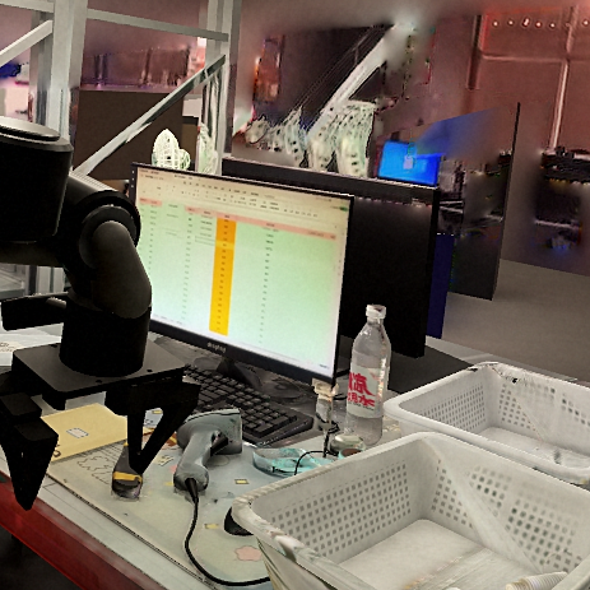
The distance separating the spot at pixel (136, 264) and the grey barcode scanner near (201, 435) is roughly 75 cm.
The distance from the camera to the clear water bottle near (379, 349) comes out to 130 cm.
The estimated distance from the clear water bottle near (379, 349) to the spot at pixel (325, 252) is 18 cm.
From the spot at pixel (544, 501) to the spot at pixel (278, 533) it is 37 cm.
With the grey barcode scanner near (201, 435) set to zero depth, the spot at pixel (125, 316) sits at -69 cm.
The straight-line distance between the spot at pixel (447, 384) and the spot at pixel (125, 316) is 92 cm.
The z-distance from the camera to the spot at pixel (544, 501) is 102 cm.
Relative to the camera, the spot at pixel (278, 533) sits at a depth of 83 cm.
